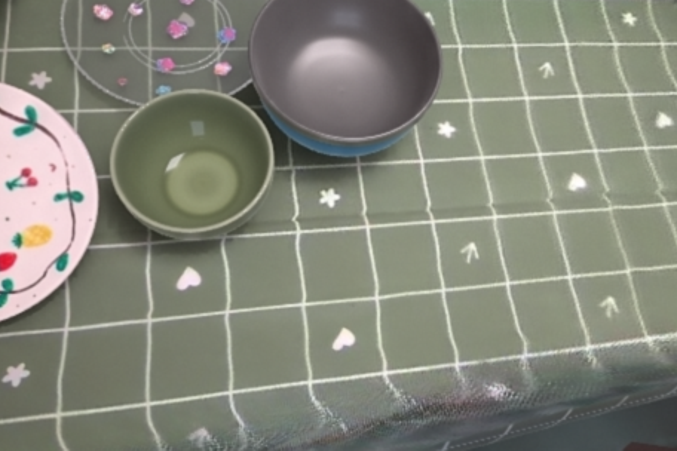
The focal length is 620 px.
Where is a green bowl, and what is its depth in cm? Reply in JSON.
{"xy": [211, 189], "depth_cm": 40.7}
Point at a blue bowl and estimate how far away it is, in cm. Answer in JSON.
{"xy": [365, 63], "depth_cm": 44.8}
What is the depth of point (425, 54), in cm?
42.5
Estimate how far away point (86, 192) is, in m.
0.368
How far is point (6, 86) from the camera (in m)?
0.361
